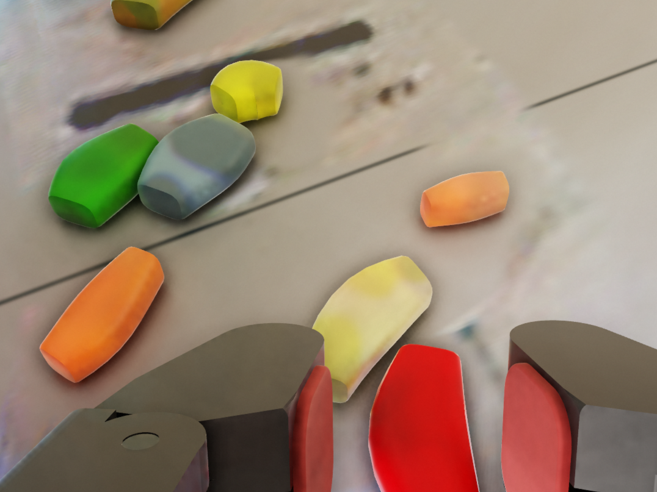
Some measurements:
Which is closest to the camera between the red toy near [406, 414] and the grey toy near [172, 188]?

The red toy

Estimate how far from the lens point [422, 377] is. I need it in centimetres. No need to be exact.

Approximately 20 cm

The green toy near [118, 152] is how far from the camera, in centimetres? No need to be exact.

Approximately 26 cm

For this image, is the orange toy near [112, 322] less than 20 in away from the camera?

Yes

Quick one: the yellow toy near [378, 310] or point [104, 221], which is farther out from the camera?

Point [104, 221]

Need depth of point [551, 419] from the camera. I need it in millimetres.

Approximately 143 mm

